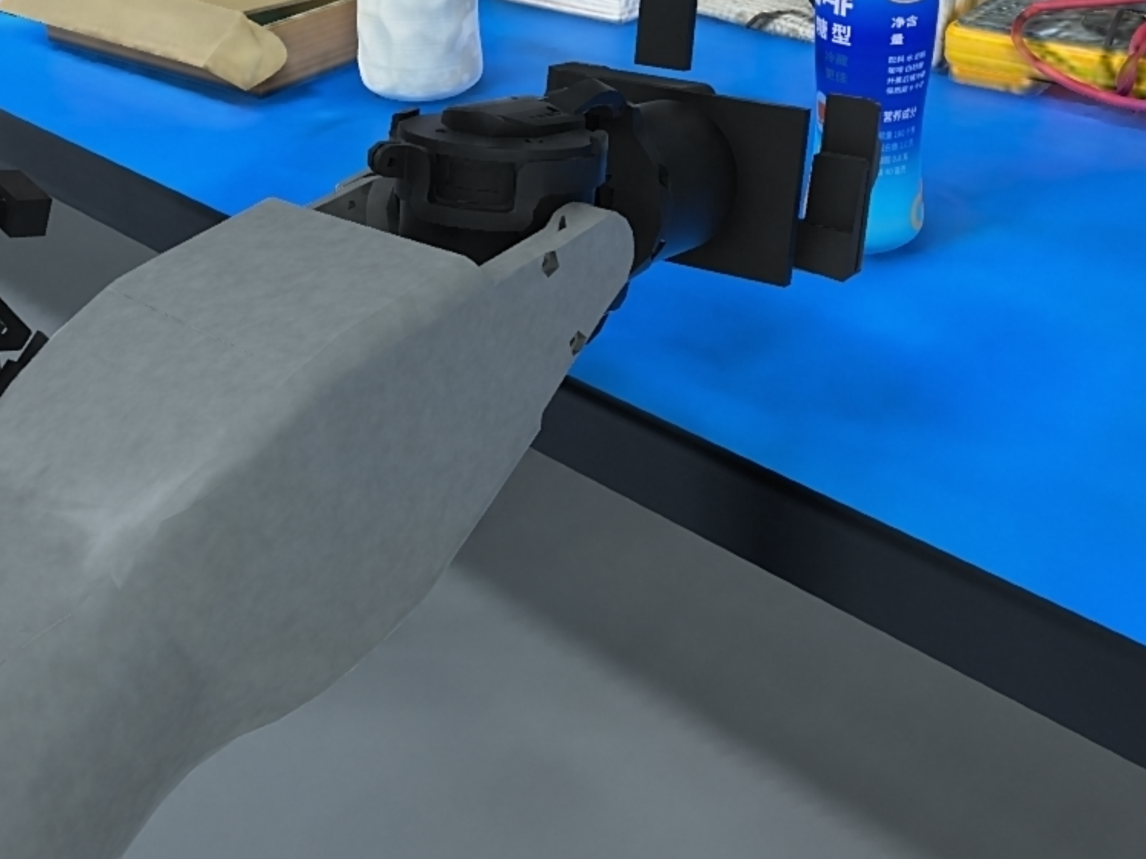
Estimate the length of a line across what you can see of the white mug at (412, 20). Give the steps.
Real span ≈ 8.0 cm
Endpoints: (357, 23), (477, 18)
Span in pixels = √((477 − 357)² + (23 − 18)²) = 120 px
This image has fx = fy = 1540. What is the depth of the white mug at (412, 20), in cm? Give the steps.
Distance = focal length × real span / span in pixels = 1540 × 8.0 / 120 = 102.7 cm
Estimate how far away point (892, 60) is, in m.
0.749
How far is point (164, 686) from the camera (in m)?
0.356
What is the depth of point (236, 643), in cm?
37.1
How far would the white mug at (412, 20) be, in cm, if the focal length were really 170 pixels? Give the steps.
Distance = focal length × real span / span in pixels = 170 × 8.0 / 120 = 11.3 cm
